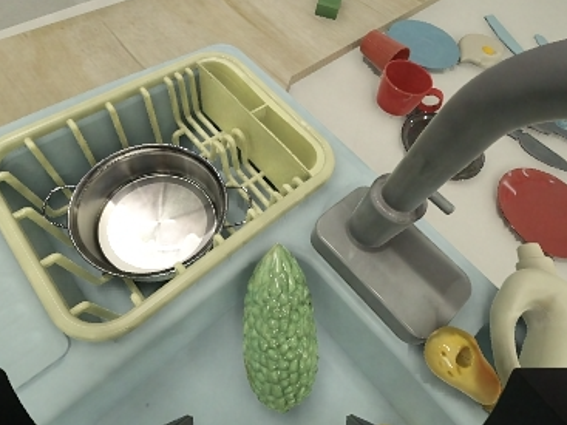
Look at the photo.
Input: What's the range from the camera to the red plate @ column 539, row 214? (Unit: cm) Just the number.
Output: 36.6
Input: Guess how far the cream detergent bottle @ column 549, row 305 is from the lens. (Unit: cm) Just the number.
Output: 18.5
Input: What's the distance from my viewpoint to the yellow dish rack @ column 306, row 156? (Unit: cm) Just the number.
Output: 24.6
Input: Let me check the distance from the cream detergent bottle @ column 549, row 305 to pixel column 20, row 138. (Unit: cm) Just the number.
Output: 30.8
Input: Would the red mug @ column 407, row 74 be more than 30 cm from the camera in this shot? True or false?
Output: true
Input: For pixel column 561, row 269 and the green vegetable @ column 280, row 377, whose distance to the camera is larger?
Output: pixel column 561, row 269
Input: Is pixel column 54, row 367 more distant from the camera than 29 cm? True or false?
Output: false
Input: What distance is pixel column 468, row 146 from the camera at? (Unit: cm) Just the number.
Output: 10.0
